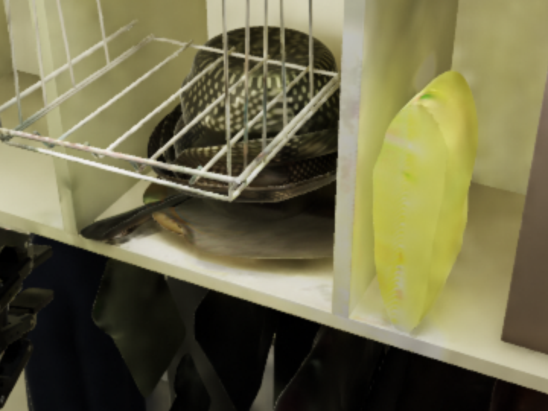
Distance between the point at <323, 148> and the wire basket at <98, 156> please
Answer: I get 27.5 centimetres.
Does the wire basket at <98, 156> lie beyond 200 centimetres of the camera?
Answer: no
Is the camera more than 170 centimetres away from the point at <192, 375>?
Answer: no
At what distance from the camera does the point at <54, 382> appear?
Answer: Approximately 145.1 centimetres.
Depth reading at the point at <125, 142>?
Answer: It's roughly 111.7 centimetres from the lens.
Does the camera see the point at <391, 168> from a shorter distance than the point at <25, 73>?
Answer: yes
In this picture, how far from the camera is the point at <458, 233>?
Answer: I'd say 89.4 centimetres.
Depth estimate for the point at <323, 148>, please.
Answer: The depth is 100.5 centimetres.
